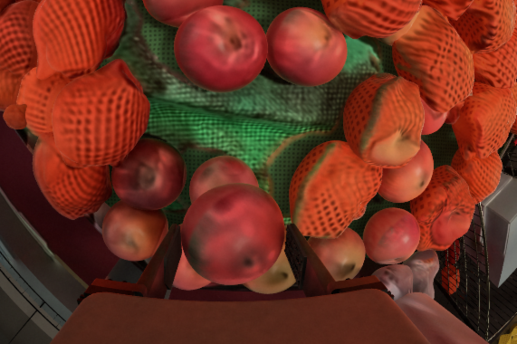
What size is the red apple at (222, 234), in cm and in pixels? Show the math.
Physical size ≈ 7.6 cm
Edge pixels: (181, 234), (284, 234)
Size in pixels = 284 − 181 = 103 px
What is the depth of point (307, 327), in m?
0.08
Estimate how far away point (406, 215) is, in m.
0.27
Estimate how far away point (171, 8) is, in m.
0.21
